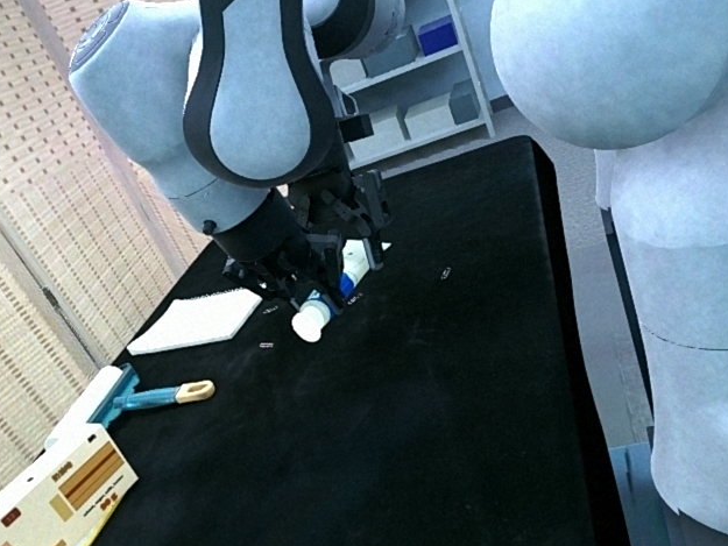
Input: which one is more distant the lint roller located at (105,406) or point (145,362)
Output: point (145,362)
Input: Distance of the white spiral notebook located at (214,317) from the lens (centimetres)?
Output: 109.9 centimeters
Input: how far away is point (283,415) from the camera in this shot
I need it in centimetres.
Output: 78.1 centimeters
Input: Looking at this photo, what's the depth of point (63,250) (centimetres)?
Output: 131.3 centimeters
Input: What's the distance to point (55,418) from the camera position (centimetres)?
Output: 122.3 centimeters
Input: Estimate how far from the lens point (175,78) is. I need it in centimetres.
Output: 50.4 centimeters
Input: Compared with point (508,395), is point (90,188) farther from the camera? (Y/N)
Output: Y
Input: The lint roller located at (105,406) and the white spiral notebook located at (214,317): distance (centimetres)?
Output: 23.9 centimeters
